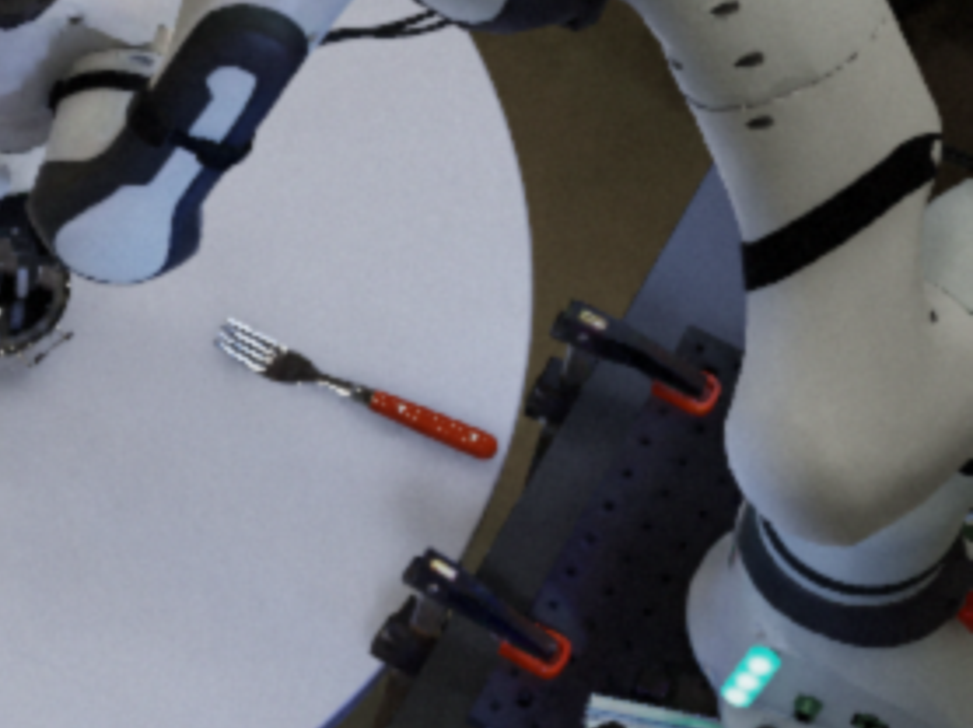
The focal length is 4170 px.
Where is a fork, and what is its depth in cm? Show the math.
Position in the image: (299, 365)
Endpoints: (217, 335), (493, 456)
Size in pixels = √((493 - 217)² + (456 - 335)²) = 301 px
Physical size ≈ 19.4 cm
Distance from the camera = focal length × physical size / size in pixels = 4170 × 19.4 / 301 = 268.8 cm
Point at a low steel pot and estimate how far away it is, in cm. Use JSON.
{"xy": [33, 351], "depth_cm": 268.7}
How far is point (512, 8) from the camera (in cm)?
203.5
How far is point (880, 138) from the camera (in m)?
2.055
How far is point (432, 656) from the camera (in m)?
2.489
